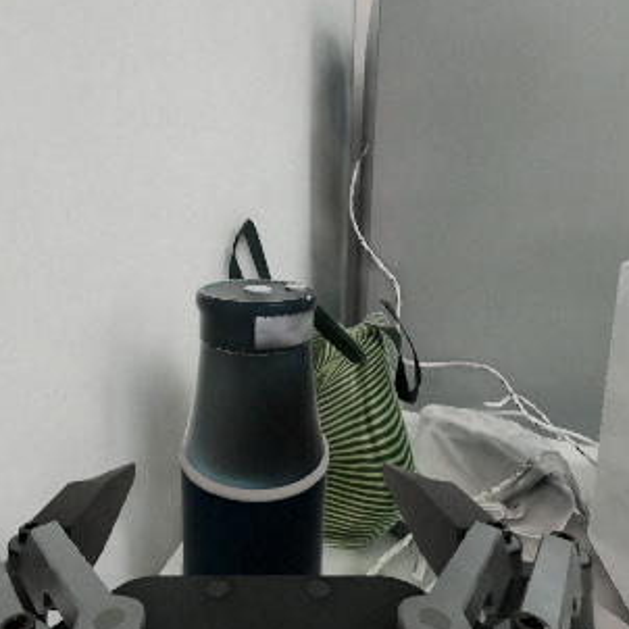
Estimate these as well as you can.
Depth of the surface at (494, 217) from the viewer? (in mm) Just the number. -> 618
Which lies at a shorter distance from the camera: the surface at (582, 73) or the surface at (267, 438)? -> surface at (267, 438)
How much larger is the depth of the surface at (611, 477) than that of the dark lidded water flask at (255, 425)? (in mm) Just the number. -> 176
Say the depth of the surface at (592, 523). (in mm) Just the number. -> 430
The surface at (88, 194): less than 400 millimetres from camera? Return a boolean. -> True
